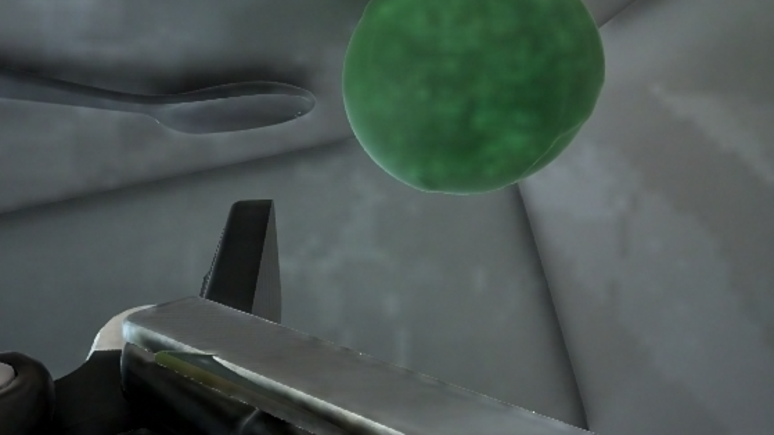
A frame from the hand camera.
Q: How far is the green ball displaced vertically from the end effector's aim, in the end effector frame?
A: 18 mm up.
Q: Distance from the end of the fingers to the spoon, please.
A: The spoon is 132 mm away.
Q: Looking through the wrist camera, do I go up or down to face the surface at (518, 261) head-on?
A: Looks like down.
Q: How far forward of the tool tip is the green ball, along the tool axis?
A: Around 52 mm forward.
Q: Fingertips: closer than 100 mm to the surface at (413, 45)? (yes/no)
A: Yes.
Q: Give me the range from the camera to the surface at (518, 261).
A: 452 mm from the camera.
Q: left/right distance from the fingertips to the green ball
A: It comes to 7 mm left.
